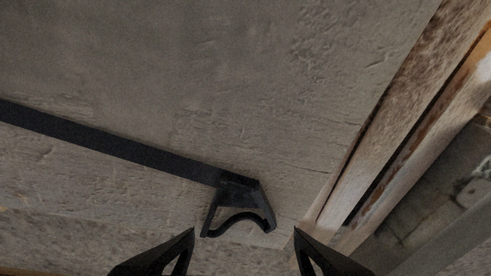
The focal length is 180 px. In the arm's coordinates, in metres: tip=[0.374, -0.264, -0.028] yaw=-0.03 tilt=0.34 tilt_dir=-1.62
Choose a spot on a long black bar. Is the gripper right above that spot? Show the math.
Long black bar: pixel (35, 119)
Where the gripper would land: (244, 196)
Offset right in the picture: about -0.205 m
Offset up in the picture: about 0.086 m
Picture right, in the arm's axes = (cos(yaw), sin(yaw)) = (cos(-0.03), sin(-0.03)) = (1.000, -0.030)
Picture up, in the arm's axes = (-sin(yaw), cos(yaw)) = (0.030, 1.000)
Move = offset right * picture right + offset up * picture up = -0.205 * (1.000, -0.030) + 0.086 * (0.030, 1.000) = (-0.202, 0.092) m
Goal = tip + move = (0.374, -0.264) + (-0.202, 0.092) = (0.172, -0.172) m
Distance to move = sqrt((-0.202)^2 + 0.092^2) = 0.222 m
Lined up (within 0.02 m)? 0.222 >= 0.02, so no
